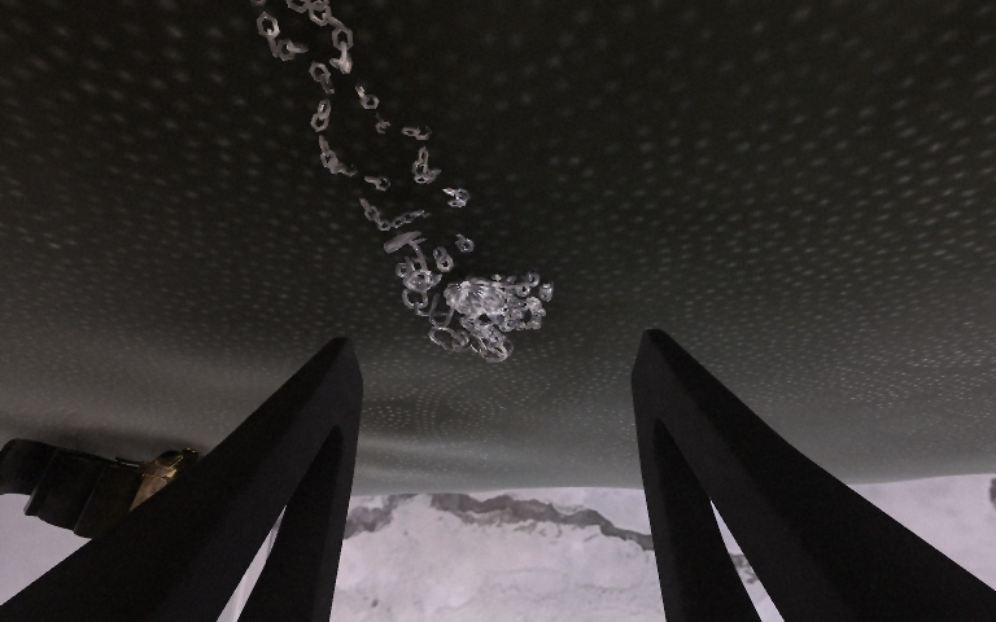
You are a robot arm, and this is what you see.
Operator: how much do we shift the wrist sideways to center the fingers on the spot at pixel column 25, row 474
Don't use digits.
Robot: One hundred ninety millimetres left
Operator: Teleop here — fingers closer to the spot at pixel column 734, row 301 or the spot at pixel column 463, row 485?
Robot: The spot at pixel column 734, row 301
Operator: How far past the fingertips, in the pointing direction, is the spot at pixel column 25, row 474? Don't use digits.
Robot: Forty-two millimetres
